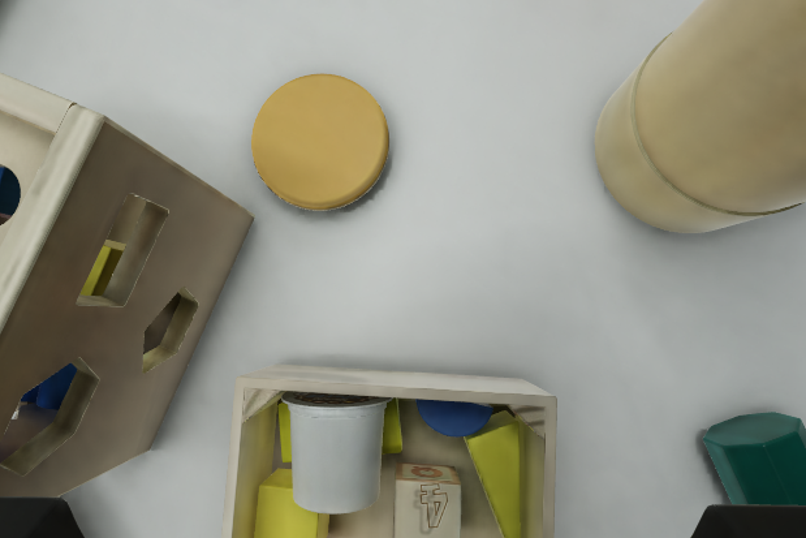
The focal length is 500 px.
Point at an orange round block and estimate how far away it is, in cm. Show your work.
Pixel: (331, 146)
Edges: (271, 191), (369, 93)
Size in the image = sqrt((369 - 271)^2 + (191 - 93)^2) = 139 px
True size: about 7.4 cm
Depth = focal length * true size / size in the image = 500 * 7.4 / 139 = 26.6 cm
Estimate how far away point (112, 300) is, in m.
0.19
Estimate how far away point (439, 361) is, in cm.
26.4
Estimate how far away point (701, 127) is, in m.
0.18
